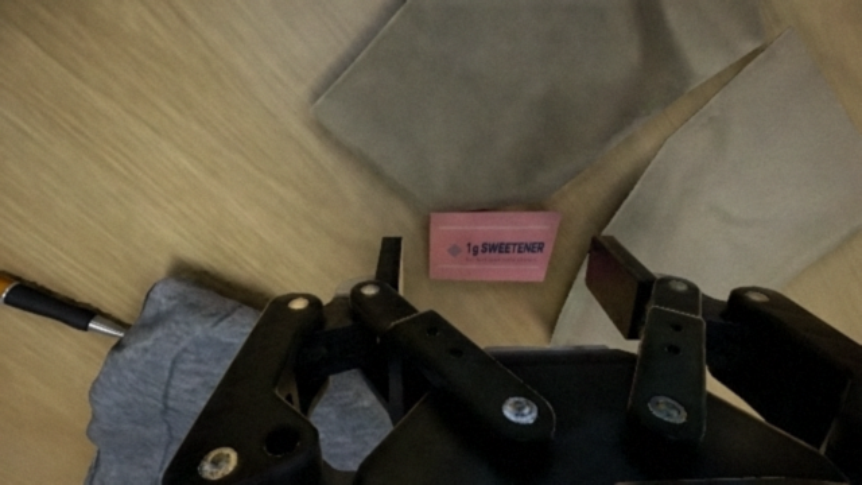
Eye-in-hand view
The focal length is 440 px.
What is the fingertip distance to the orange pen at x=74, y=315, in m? 0.194 m, roughly.
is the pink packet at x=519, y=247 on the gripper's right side yep
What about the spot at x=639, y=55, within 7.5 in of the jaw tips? yep
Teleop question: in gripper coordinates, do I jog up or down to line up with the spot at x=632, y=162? It's up.
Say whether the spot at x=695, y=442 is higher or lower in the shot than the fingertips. The spot at x=695, y=442 is lower in the shot.
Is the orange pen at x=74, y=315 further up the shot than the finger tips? Nope.
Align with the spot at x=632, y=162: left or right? It's right for the spot at x=632, y=162.
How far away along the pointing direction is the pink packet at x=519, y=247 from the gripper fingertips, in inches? Approximately 0.8 in.
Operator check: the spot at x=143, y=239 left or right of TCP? From what I can see, left.
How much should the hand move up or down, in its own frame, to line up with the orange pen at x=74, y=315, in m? It's 0.040 m down.
